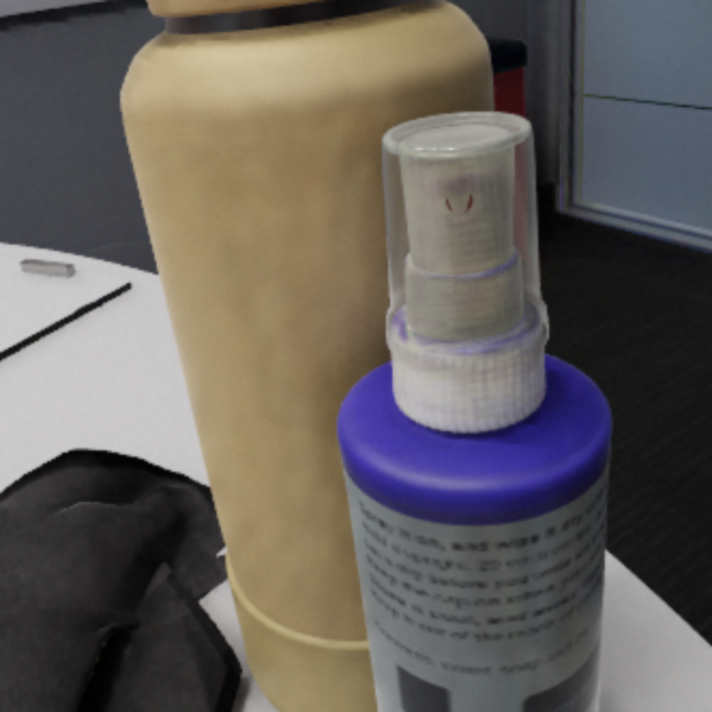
Input: Camera-to-pixel (284, 672) range? No need to be exact. Tell me briefly.
Output: Pixel (284, 672) is at a depth of 24 centimetres.
Input: What is the true 3D distance from pixel (494, 584) to pixel (183, 522)? No need to be exact. Tell me briefly.
Output: distance from pixel (494, 584) to pixel (183, 522) is roughly 22 centimetres
Input: Please determine how far apart pixel (284, 672) and pixel (565, 592) are. No need to be exact. Tell me briefly.
Output: The estimated distance from pixel (565, 592) to pixel (284, 672) is 12 centimetres.
Input: Estimate, in the real 3D scene, the distance from pixel (625, 623) to pixel (537, 481). No need to be exact. Tell me briefly.
Output: From pixel (625, 623) to pixel (537, 481) it is 17 centimetres.
Input: Please tell me the depth of pixel (494, 584) as seen from the camera. No need to be exact. Tell me briefly.
Output: The camera depth at pixel (494, 584) is 14 centimetres.
Input: Pixel (537, 481) is how far from the camera? No need to be exact. Tell me briefly.
Output: The distance between the lens and pixel (537, 481) is 13 centimetres.
Input: For pixel (71, 457) and pixel (565, 592), whose distance to the camera is larger? Use a full sentence.
Output: Seen from the camera, of pixel (71, 457) and pixel (565, 592) the further one is pixel (71, 457).
Input: From the camera, how far is pixel (183, 522)? No need to be exact. Tell me briefly.
Output: Pixel (183, 522) appears at a camera distance of 33 centimetres.
